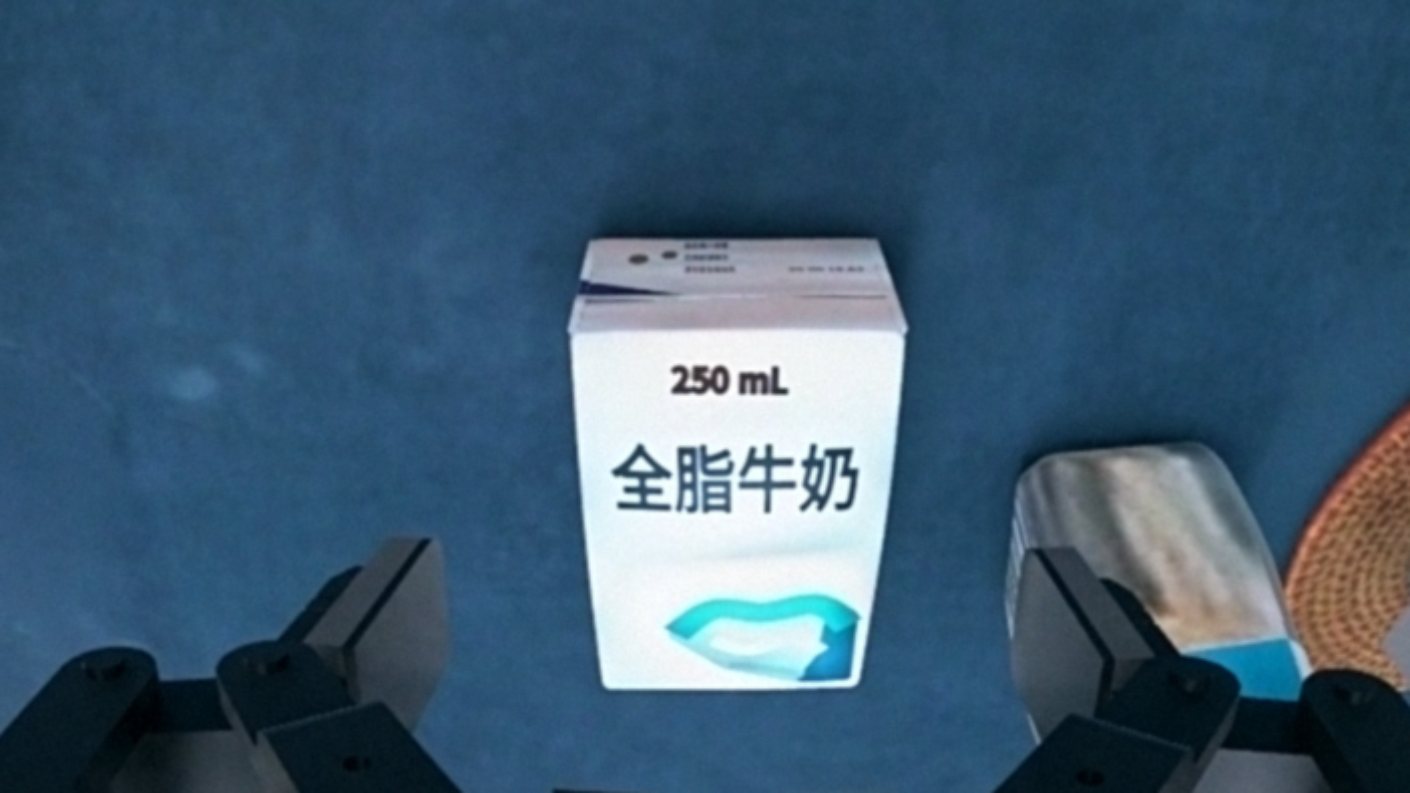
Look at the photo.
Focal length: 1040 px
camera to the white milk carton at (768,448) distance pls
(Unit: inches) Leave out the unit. 8.1
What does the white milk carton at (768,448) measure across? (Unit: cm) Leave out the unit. 6.4
